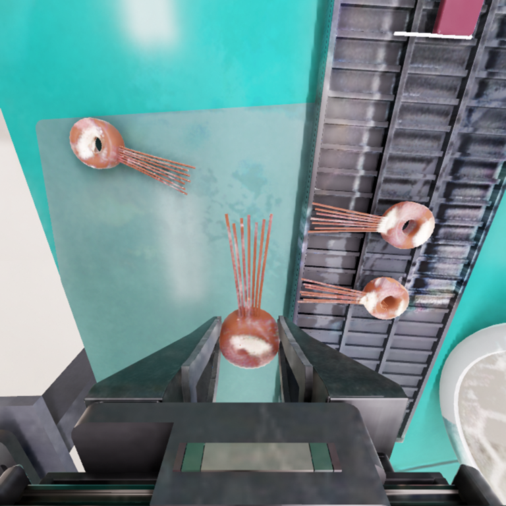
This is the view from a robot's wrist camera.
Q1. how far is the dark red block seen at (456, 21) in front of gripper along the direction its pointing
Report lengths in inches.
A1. approximately 2.3 inches

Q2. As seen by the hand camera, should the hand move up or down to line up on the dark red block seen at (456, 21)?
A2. up

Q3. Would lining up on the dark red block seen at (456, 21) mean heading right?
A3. yes

